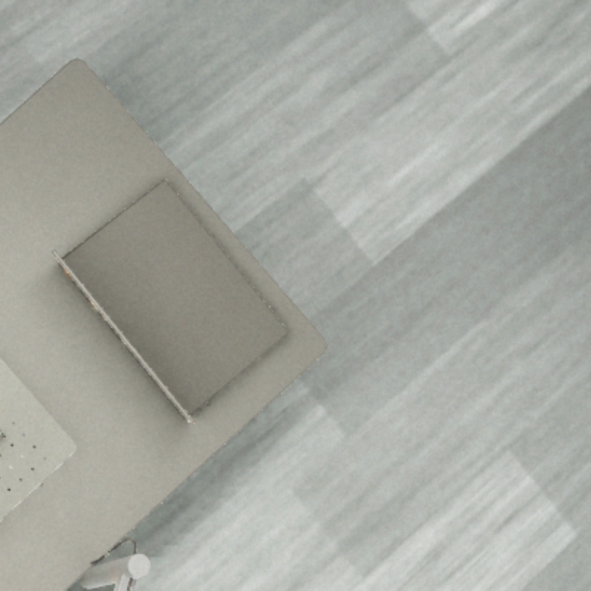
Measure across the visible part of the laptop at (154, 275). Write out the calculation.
Real span: about 34.0 cm
Edges: (110, 220), (237, 377)
Apparent span = sqrt((237 - 110)^2 + (377 - 220)^2) = 202 px
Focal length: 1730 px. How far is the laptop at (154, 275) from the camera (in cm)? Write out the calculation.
Depth = focal length * real span / apparent span = 1730 * 34.0 / 202 = 291.2 cm
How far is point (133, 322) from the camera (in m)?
2.883
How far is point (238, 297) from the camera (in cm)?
294.3
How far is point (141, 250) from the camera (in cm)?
291.2
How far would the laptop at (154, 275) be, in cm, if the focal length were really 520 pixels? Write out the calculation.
Depth = focal length * real span / apparent span = 520 * 34.0 / 202 = 87.5 cm
